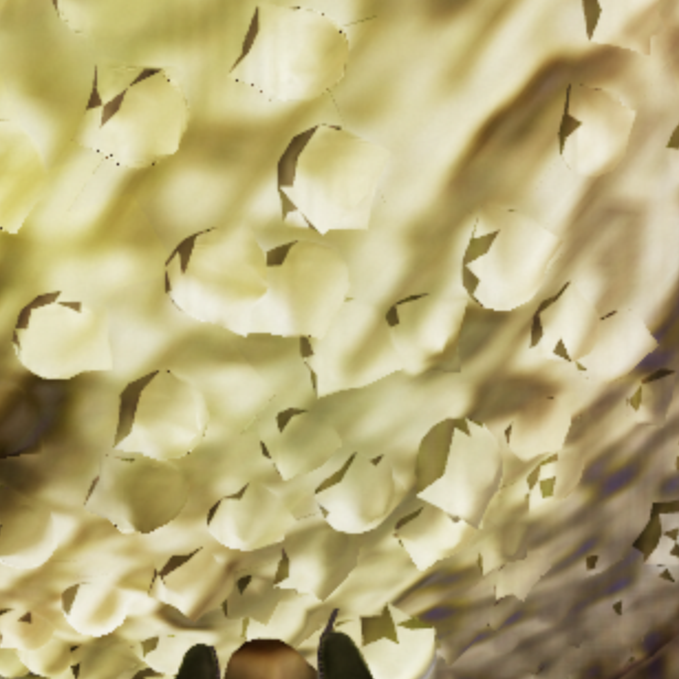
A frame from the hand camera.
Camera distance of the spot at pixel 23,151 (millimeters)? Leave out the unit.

78

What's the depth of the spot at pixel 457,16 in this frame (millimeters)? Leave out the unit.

89

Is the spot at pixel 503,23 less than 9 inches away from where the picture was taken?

yes

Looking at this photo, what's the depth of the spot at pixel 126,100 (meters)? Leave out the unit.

0.074

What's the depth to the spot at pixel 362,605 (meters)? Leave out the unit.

0.143

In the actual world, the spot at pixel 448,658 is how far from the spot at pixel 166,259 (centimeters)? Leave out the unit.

12.3

